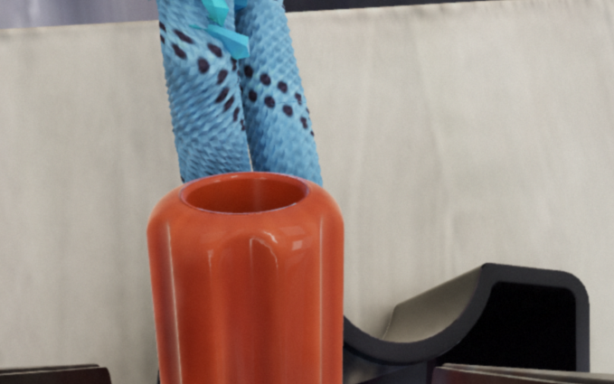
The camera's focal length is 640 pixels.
Is the gap between the camera and pixel column 391, row 206 smaller than 9 cm? Reply YES or NO.

NO

what depth is the orange screwdriver at column 229, row 284 at
In centimetres, please. No need to be exact. Just the number.

8

camera distance: the blue rope at column 208, row 43 less than pixel column 67, row 30? Reply YES or NO.

YES

